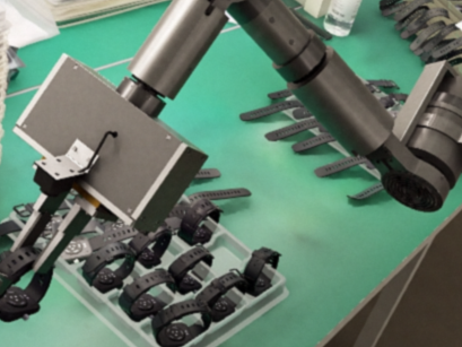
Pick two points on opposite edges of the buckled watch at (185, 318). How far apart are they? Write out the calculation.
Actual span ≈ 7.2 cm
Edge pixels: (154, 339), (207, 304)
Span in pixels = √((207 − 154)² + (339 − 304)²) = 64 px
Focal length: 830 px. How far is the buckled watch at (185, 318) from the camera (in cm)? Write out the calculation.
Depth = focal length × actual span / span in pixels = 830 × 7.2 / 64 = 93.4 cm
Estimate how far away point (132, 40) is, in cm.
148.4
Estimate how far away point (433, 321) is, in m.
2.335
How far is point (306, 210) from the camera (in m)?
1.276
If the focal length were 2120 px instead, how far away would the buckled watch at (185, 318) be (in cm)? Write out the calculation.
Depth = focal length × actual span / span in pixels = 2120 × 7.2 / 64 = 238.5 cm
